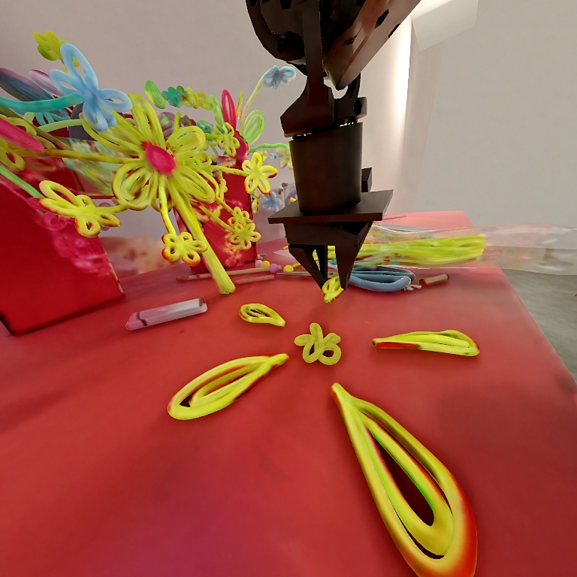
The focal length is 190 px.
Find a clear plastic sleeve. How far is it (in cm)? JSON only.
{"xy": [532, 243], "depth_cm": 22.6}
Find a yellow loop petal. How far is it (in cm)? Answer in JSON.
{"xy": [331, 294], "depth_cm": 20.5}
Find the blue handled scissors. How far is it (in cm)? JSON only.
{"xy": [388, 275], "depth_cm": 27.3}
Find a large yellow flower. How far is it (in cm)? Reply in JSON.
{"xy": [167, 169], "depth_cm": 23.2}
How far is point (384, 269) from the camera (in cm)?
30.7
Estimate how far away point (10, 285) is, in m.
0.206
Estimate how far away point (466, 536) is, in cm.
6.0
